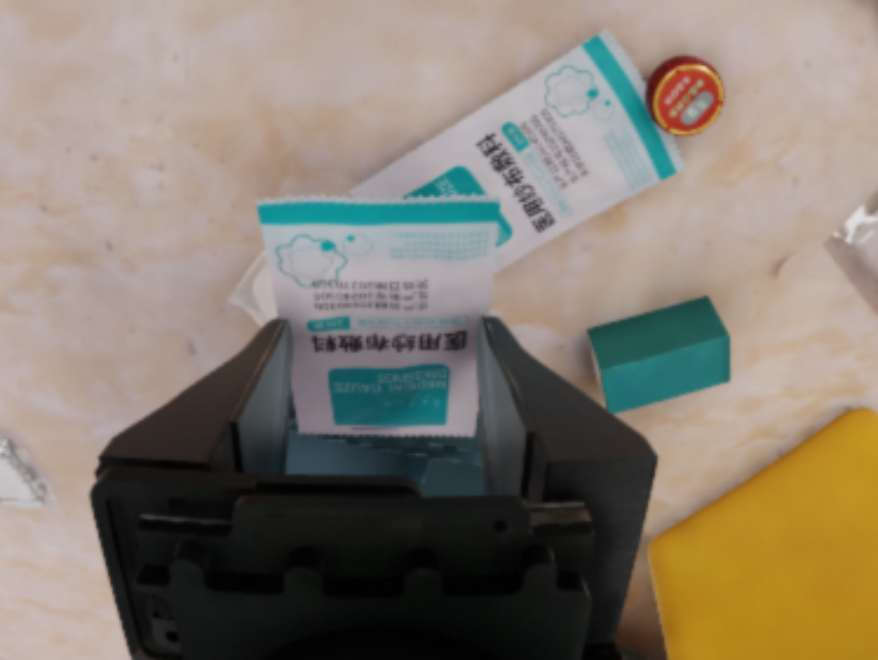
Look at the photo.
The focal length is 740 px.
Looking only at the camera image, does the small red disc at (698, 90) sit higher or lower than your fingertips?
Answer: Higher
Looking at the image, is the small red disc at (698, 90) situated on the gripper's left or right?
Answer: Right
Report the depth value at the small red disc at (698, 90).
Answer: Approx. 220 millimetres
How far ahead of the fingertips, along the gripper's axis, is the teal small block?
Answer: Approx. 49 millimetres
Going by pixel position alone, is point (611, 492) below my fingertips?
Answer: Yes
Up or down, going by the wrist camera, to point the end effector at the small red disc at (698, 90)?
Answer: Up
